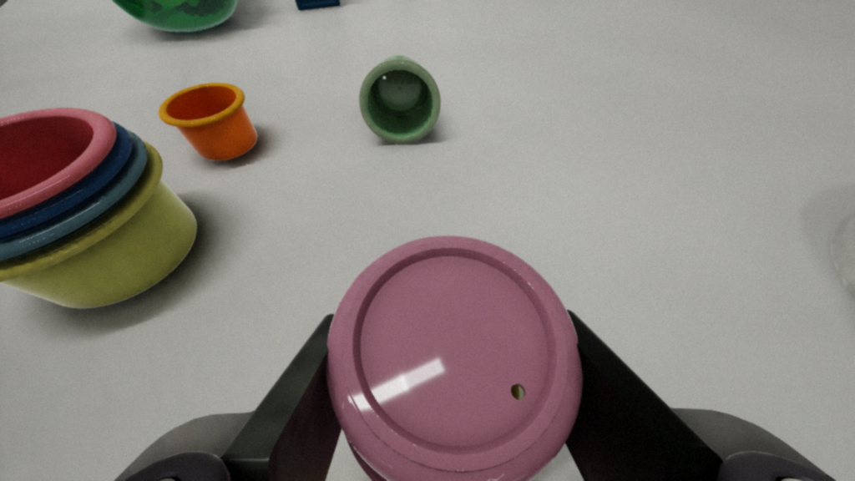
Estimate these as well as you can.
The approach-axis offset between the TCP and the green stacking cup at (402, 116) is 18.6 centimeters.
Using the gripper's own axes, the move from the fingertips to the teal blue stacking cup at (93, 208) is 13.2 centimeters left, 2.9 centimeters up and 4.4 centimeters forward.
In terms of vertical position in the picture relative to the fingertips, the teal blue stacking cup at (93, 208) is further up.
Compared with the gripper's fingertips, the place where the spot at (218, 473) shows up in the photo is lower.
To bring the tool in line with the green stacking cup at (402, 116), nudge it left.
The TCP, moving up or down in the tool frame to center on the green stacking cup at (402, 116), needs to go 8.6 centimeters up.
